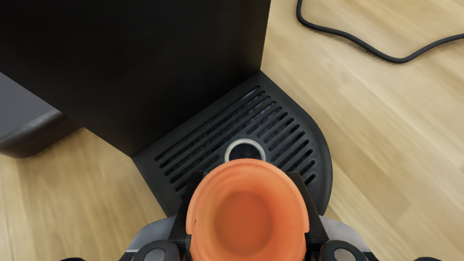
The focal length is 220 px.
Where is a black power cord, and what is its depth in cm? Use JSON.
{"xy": [327, 30], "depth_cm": 24.4}
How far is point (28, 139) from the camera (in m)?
0.16
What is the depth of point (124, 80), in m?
0.10
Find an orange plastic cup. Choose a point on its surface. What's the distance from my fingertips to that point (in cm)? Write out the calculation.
Where the fingertips would meet: pixel (245, 190), depth ≈ 10.3 cm
Orange plastic cup: pixel (260, 232), depth ≈ 10.7 cm
Ahead = object depth - fingertip depth = 10.7 - 10.3 = 0.4 cm
Right of the fingertips ≈ 0.7 cm
Down from the fingertips ≈ 2.2 cm
Distance = √(ahead² + right² + down²) = √(0.4² + 0.7² + 2.2²) = 2.3 cm
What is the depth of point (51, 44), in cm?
7.0
